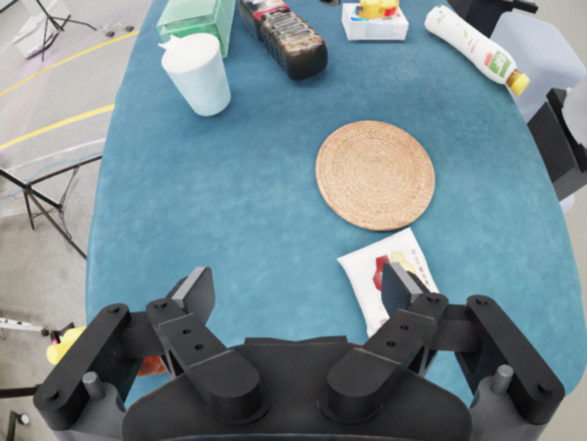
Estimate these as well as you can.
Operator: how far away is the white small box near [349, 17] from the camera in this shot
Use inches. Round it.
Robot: 17 in
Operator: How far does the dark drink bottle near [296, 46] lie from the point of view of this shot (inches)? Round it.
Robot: 15 in
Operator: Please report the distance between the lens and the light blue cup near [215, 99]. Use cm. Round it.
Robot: 39 cm
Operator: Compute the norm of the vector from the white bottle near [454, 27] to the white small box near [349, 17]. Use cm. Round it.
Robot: 19 cm
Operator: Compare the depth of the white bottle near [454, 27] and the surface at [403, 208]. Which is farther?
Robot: the white bottle near [454, 27]
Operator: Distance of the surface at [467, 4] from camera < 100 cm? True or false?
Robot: true
